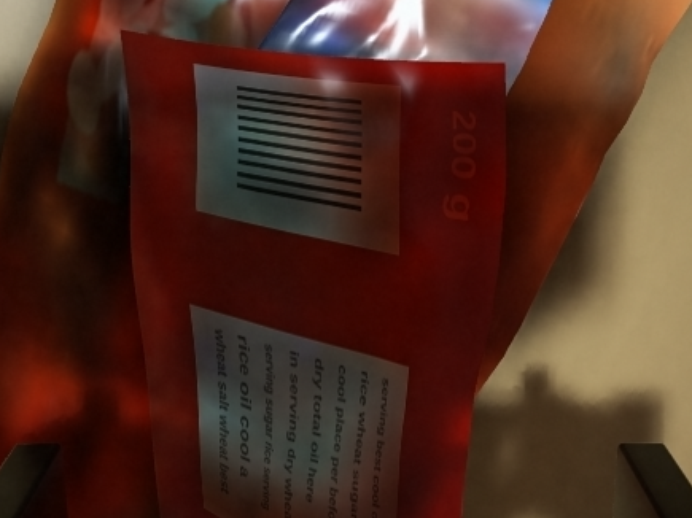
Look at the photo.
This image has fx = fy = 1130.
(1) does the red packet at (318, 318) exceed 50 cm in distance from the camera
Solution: nope
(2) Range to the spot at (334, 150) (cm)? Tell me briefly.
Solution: Around 19.6 cm.
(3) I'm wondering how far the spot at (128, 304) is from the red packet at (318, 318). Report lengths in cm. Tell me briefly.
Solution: My estimate is 4.2 cm.
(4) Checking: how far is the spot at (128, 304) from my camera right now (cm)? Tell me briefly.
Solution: Depth: 22.2 cm.
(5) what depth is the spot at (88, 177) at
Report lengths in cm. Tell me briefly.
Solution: Approximately 22.1 cm.
